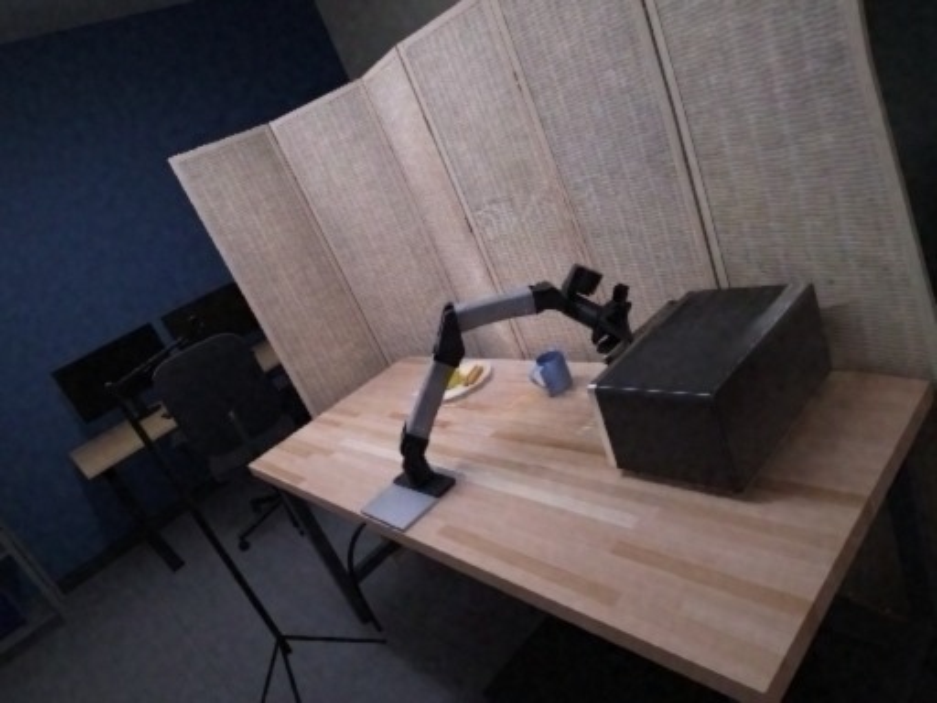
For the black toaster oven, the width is 0.5 m.
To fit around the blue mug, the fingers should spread 0.1 m.
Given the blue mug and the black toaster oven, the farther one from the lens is the blue mug.
